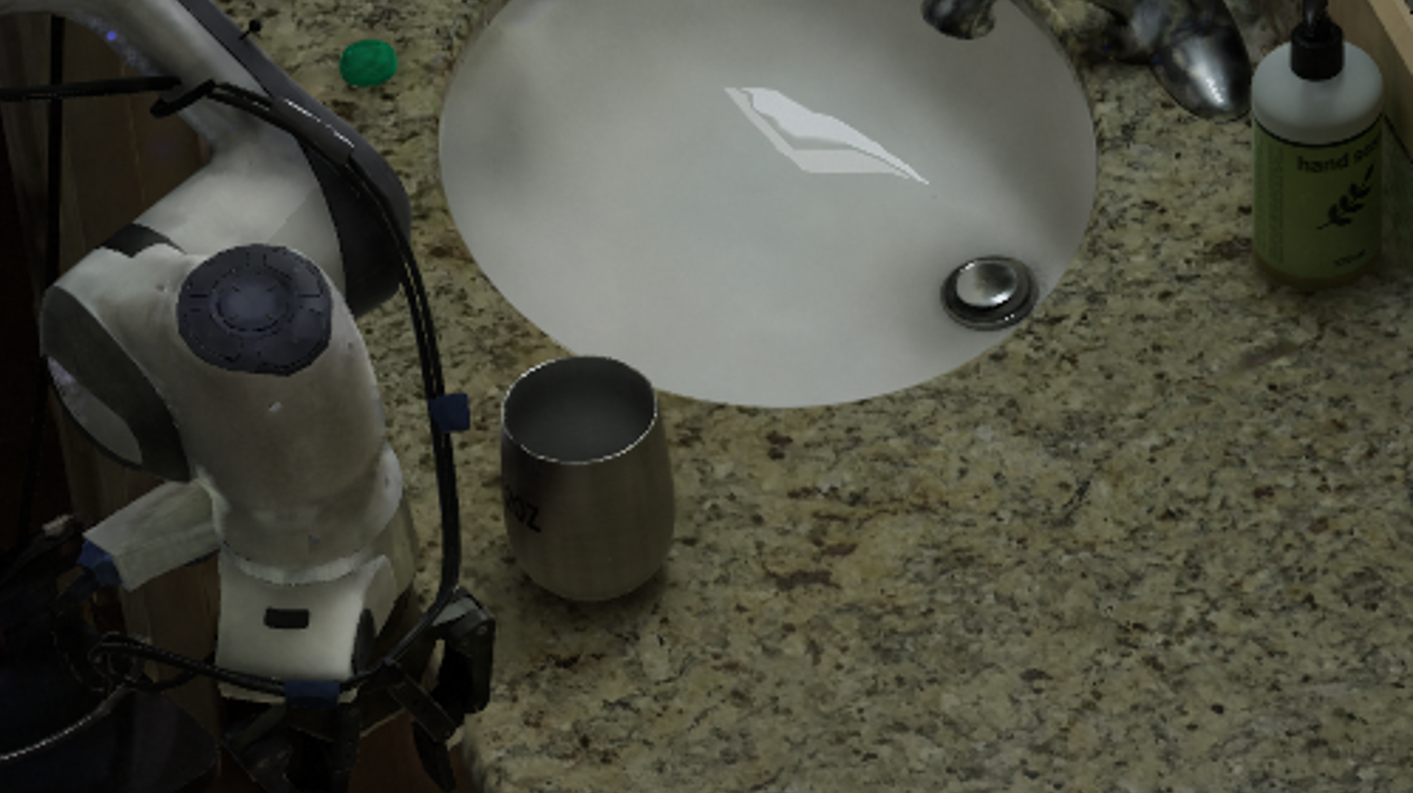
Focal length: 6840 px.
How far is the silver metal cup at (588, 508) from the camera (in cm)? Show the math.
True size ≈ 12.3 cm
Endpoints: (588, 354), (588, 599)
Apparent size = 599 - 354 = 245 px
Distance from the camera = focal length · true size / apparent size = 6840 · 12.3 / 245 = 343.4 cm
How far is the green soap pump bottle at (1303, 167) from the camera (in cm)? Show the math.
True size ≈ 6.5 cm
Endpoints: (1251, 167), (1381, 167)
Apparent size = 1381 - 1251 = 130 px
Distance from the camera = focal length · true size / apparent size = 6840 · 6.5 / 130 = 342.0 cm
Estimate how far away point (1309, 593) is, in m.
3.410
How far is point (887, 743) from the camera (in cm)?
338.2
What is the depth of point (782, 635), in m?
3.441
